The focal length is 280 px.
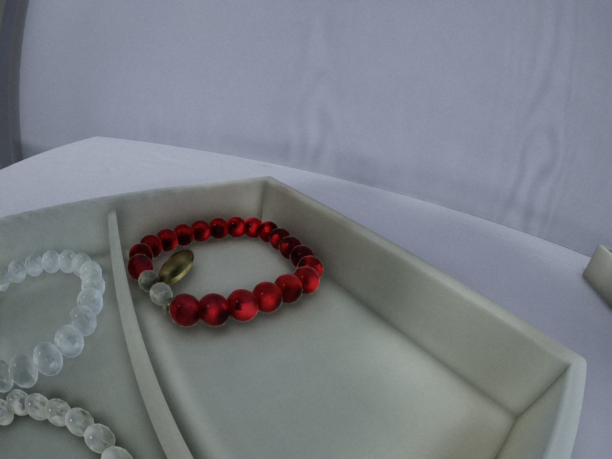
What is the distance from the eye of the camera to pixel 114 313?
6.5 cm

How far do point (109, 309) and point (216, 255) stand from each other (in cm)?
4.5

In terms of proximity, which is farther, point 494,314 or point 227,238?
point 227,238

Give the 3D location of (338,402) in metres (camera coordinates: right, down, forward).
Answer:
(0.007, 0.038, 0.053)

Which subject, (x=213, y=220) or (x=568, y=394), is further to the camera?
(x=213, y=220)

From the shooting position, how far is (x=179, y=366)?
2.18 inches

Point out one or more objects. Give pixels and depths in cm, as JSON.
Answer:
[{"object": "red bead bracelet", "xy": [236, 304], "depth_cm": 6.9}, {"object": "white bead bracelet", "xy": [49, 408], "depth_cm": 3.0}, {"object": "clear bead bracelet", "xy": [28, 369], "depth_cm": 3.4}]

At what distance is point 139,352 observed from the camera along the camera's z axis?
0.038 m

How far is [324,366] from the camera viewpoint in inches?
2.45

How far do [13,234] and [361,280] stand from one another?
12.6 cm

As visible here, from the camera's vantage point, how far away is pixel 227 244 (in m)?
0.110

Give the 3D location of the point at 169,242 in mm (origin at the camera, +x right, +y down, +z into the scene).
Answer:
(-50, 5, 95)

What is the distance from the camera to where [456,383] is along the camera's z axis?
5.8cm

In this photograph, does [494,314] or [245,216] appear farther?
[245,216]

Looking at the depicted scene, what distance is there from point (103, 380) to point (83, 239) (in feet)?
0.198

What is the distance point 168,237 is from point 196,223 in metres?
0.014

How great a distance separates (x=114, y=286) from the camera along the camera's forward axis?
7.5 cm

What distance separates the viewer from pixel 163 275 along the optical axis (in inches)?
2.98
